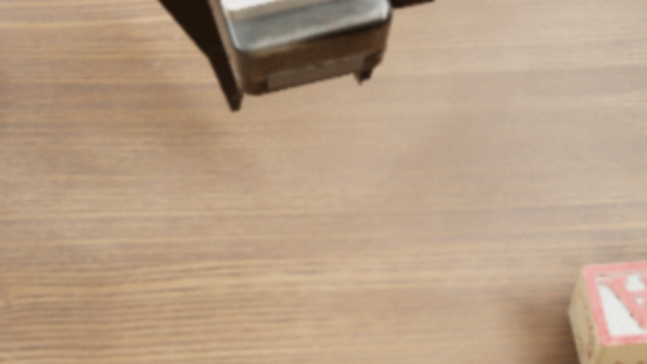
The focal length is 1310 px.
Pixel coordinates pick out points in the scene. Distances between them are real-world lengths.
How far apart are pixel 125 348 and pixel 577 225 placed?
0.170 m

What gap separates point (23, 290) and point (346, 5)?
20.7cm

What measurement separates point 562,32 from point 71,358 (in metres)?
0.238

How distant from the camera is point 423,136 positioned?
0.515 metres

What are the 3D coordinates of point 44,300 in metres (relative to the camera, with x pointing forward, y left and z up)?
(0.474, 0.101, -0.043)

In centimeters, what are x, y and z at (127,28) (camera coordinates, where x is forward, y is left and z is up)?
(54.6, 8.2, 6.5)

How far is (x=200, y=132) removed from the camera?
51.6 cm

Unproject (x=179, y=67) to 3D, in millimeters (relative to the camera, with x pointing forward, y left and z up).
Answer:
(534, 59, 47)

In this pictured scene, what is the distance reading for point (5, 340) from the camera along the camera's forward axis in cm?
46.5

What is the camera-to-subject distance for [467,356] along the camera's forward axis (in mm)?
463

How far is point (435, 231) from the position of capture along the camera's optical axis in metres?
0.491

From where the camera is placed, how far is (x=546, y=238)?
48.9 centimetres

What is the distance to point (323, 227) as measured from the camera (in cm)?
49.1

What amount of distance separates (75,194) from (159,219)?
0.035m

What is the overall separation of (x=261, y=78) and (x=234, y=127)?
0.185 metres

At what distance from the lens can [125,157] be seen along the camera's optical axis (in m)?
0.509

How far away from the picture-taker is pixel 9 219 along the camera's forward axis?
493 millimetres

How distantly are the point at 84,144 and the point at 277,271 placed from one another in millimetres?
96
